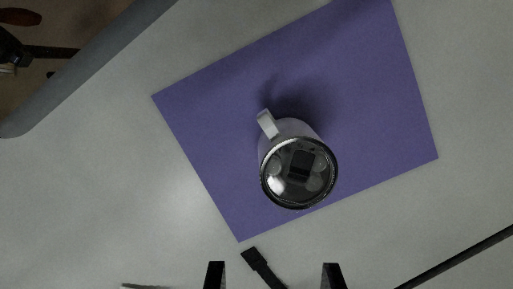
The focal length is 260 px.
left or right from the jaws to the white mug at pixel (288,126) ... Right.
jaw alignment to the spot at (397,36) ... Right: 17.2 centimeters, up: 11.4 centimeters.
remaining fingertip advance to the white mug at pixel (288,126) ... 20.2 centimeters.
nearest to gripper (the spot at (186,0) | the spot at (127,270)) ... The spot at (186,0).
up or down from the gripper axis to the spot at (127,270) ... Down.
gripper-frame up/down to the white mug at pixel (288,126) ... Up: 1.3 centimeters.
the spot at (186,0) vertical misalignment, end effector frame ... Up: 15.5 centimeters.
